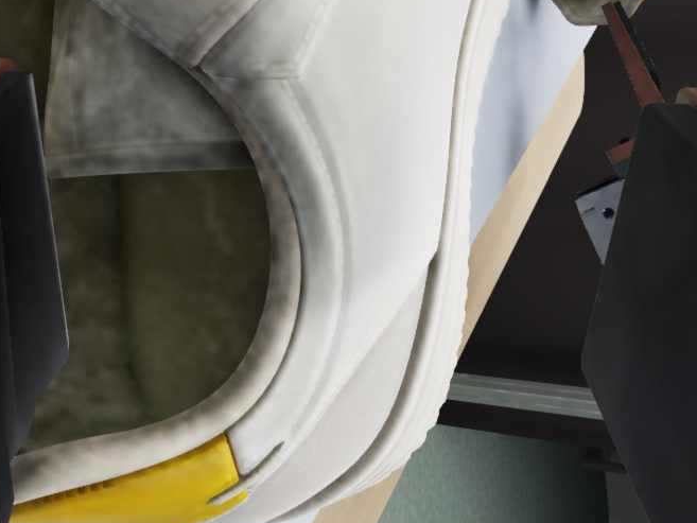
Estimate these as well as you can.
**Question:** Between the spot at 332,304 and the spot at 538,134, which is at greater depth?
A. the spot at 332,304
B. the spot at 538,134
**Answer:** B. the spot at 538,134

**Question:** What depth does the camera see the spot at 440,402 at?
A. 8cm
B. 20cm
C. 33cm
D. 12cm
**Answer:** D. 12cm

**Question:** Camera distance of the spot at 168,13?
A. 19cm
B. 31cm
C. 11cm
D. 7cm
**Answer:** D. 7cm

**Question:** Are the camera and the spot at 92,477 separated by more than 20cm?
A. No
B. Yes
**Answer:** A. No

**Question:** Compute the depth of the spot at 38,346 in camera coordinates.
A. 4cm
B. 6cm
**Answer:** B. 6cm

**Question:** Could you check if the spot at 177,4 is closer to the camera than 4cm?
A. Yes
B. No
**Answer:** B. No

